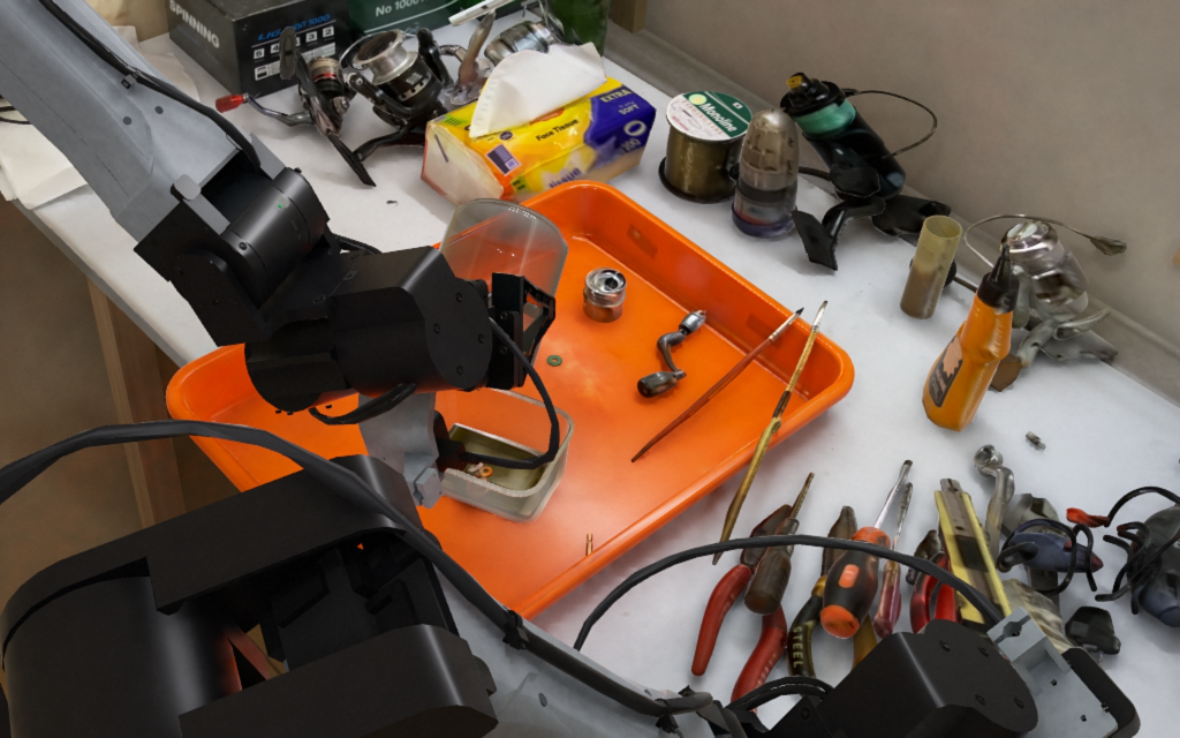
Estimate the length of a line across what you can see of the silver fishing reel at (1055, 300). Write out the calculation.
Physical size ≈ 11.3 cm
Edges: (1040, 216), (1066, 360)
Apparent size = √((1066 - 1040)² + (360 - 216)²) = 146 px
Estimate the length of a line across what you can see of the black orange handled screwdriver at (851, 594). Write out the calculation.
Physical size ≈ 3.2 cm
Edges: (824, 588), (873, 600)
Apparent size = √((873 - 824)² + (600 - 588)²) = 50 px
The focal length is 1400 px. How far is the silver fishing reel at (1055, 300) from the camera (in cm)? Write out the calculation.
Distance from the camera = focal length × physical size / apparent size = 1400 × 11.3 / 146 = 108.4 cm
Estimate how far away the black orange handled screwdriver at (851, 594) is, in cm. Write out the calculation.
Distance from the camera = focal length × physical size / apparent size = 1400 × 3.2 / 50 = 89.6 cm
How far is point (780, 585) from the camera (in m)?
0.872
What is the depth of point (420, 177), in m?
1.206
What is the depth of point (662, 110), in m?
1.310
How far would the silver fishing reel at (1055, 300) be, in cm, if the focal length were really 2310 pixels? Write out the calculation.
Distance from the camera = focal length × physical size / apparent size = 2310 × 11.3 / 146 = 178.8 cm
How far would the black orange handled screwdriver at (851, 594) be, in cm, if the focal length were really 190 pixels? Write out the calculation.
Distance from the camera = focal length × physical size / apparent size = 190 × 3.2 / 50 = 12.2 cm
